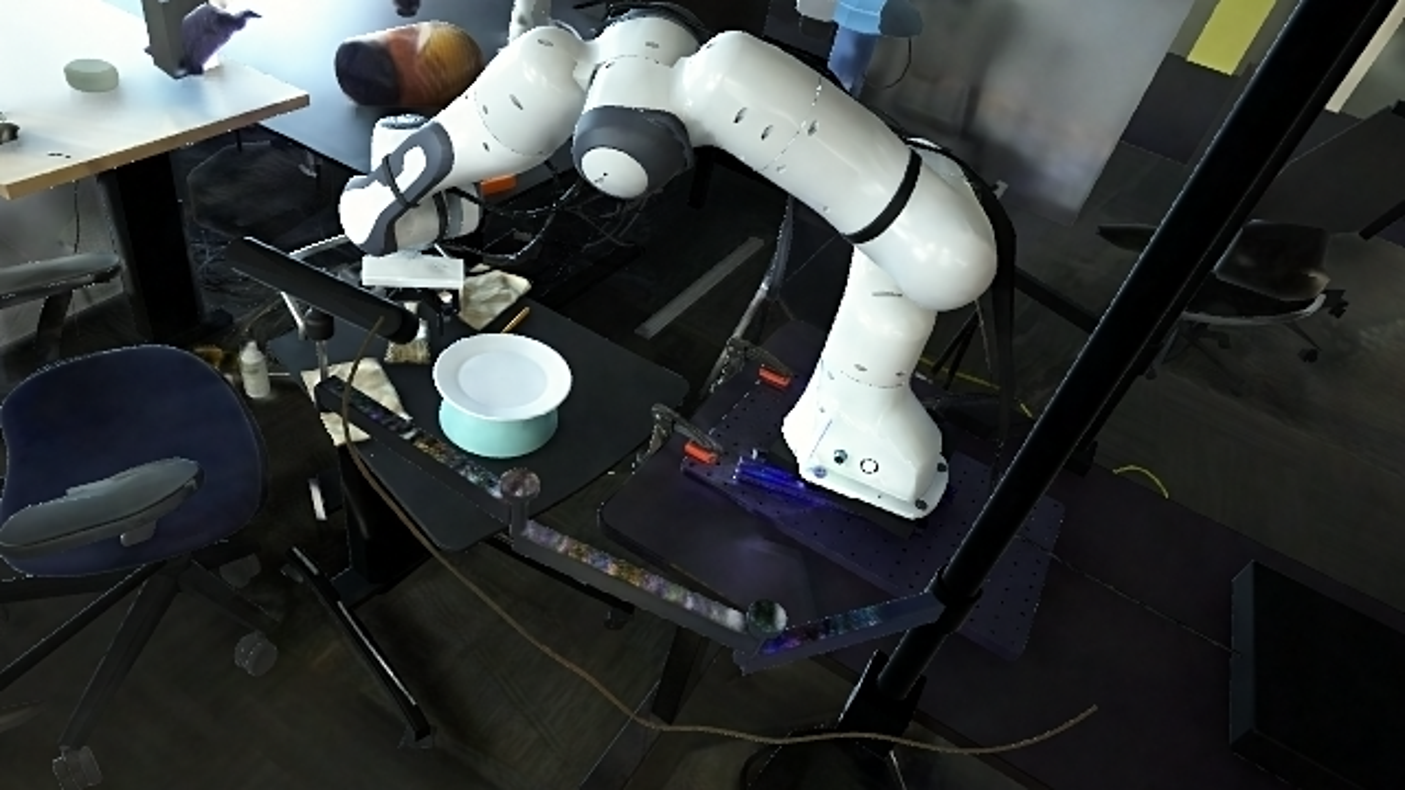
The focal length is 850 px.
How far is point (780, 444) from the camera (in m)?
1.09
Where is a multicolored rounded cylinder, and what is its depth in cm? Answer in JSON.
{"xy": [369, 69], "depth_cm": 220.0}
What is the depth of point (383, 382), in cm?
125.8
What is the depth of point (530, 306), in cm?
148.6
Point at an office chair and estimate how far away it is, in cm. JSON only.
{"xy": [198, 472], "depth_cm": 117.9}
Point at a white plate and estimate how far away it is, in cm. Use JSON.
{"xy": [523, 374], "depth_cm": 123.4}
